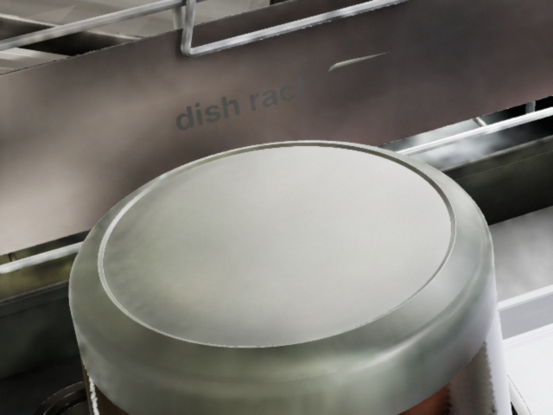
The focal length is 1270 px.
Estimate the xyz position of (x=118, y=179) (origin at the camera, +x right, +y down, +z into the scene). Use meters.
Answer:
(-0.068, -0.012, 0.546)

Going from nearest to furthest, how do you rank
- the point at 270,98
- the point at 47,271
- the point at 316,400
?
1. the point at 316,400
2. the point at 270,98
3. the point at 47,271

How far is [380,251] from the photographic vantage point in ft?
0.922

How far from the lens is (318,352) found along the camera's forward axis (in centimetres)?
25.5

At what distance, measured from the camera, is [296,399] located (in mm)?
254

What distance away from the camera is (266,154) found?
32.2cm

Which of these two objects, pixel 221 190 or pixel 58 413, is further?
pixel 58 413

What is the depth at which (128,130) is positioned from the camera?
0.536 metres

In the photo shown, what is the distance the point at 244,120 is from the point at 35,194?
0.095 meters

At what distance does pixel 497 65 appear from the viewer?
22.94 inches

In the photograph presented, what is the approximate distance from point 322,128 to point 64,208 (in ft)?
0.391

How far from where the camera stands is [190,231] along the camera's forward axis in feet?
0.973

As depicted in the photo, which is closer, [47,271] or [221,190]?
[221,190]

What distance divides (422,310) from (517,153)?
0.372 metres

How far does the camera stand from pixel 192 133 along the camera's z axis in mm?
547

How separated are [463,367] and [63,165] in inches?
11.67

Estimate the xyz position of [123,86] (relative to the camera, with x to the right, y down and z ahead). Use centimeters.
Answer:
(-6.3, -5.0, 52.6)

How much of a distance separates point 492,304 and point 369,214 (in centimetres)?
3.5

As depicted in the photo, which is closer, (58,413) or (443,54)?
(58,413)

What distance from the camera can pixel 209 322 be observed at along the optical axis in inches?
10.50

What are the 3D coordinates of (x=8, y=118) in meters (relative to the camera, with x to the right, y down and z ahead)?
(-0.109, -0.036, 0.516)

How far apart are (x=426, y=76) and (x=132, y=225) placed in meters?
0.296

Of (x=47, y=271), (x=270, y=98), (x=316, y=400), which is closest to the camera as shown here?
(x=316, y=400)
